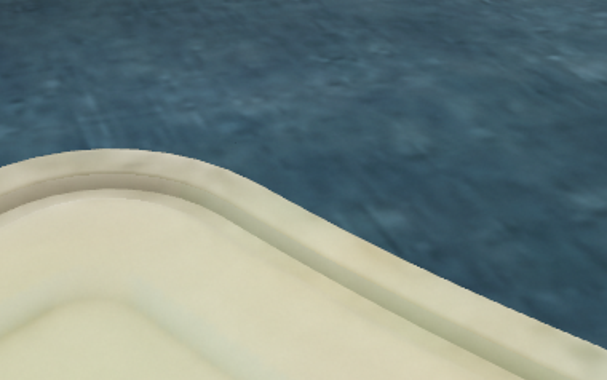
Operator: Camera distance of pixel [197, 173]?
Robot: 166 mm
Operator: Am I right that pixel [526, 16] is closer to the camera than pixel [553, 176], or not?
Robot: Nope
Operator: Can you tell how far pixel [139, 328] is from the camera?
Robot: 136 mm
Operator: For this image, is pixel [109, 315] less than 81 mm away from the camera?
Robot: Nope
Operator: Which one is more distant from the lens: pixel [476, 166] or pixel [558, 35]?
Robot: Pixel [558, 35]
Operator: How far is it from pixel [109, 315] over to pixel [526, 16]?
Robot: 268 mm
